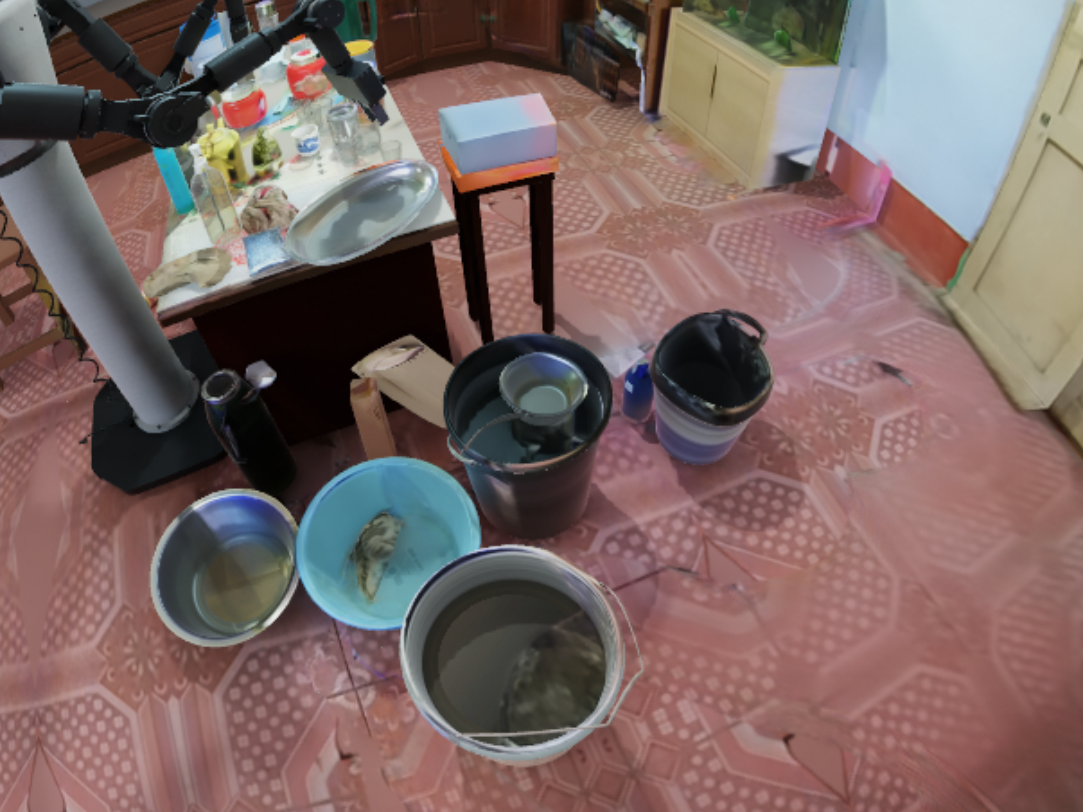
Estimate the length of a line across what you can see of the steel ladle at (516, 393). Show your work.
Actual span ~ 11.8 cm
Edge pixels: (507, 364), (525, 421)
Span in the image = sqrt((525 - 507)**2 + (421 - 364)**2) = 60 px
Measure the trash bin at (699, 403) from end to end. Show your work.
Actual span ~ 32.7 cm
Edge pixels: (706, 312), (720, 457)
Span in the image = sqrt((720 - 706)**2 + (457 - 312)**2) = 146 px
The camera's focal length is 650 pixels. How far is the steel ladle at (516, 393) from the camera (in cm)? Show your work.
Depth = focal length * actual span / span in the image = 650 * 11.8 / 60 = 127.8 cm
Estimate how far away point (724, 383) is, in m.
1.488
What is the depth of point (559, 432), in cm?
121.1
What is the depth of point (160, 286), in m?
1.037
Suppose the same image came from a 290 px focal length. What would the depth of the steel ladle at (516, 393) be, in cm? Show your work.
Depth = focal length * actual span / span in the image = 290 * 11.8 / 60 = 57.0 cm
